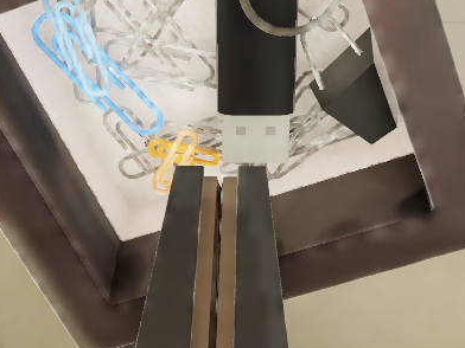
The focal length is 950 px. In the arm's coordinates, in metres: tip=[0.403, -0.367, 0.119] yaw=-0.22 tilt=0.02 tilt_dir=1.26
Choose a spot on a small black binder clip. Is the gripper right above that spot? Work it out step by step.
Small black binder clip: pixel (351, 78)
Spot straight below the gripper: (226, 129)
Error right in the picture ≈ 0.022 m
Error up in the picture ≈ 0.012 m
Picture right, in the arm's axes = (cos(yaw), sin(yaw)) = (cos(-0.22), sin(-0.22)) = (0.976, -0.218)
Picture up, in the arm's axes = (-sin(yaw), cos(yaw)) = (0.218, 0.976)
Move = error right * picture right + error up * picture up = 0.022 * (0.976, -0.218) + 0.012 * (0.218, 0.976) = (0.024, 0.007) m
Target = tip + move = (0.403, -0.367) + (0.024, 0.007) = (0.427, -0.360) m
Length of the move = sqrt(0.024^2 + 0.007^2) = 0.025 m
Lined up (within 0.02 m)? 0.025 >= 0.02, so no
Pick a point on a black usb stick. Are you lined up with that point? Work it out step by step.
Black usb stick: pixel (254, 84)
Spot straight below the gripper: (226, 129)
Error right in the picture ≈ 0.005 m
Error up in the picture ≈ 0.011 m
Picture right, in the arm's axes = (cos(yaw), sin(yaw)) = (cos(-0.22), sin(-0.22)) = (0.976, -0.218)
Picture up, in the arm's axes = (-sin(yaw), cos(yaw)) = (0.218, 0.976)
Move = error right * picture right + error up * picture up = 0.005 * (0.976, -0.218) + 0.011 * (0.218, 0.976) = (0.007, 0.010) m
Target = tip + move = (0.403, -0.367) + (0.007, 0.010) = (0.410, -0.357) m
Length of the move = sqrt(0.007^2 + 0.010^2) = 0.012 m
Lined up (within 0.02 m)? 0.012 < 0.02, so yes
